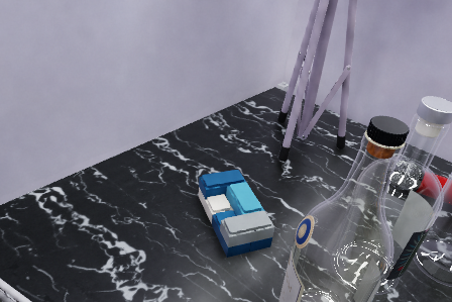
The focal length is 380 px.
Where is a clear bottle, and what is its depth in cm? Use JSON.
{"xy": [342, 278], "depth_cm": 31.8}
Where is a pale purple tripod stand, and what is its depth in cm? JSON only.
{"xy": [317, 36], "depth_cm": 57.4}
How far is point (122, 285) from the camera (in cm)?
44.3
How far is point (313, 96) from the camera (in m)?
0.668
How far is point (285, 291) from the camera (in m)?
0.390
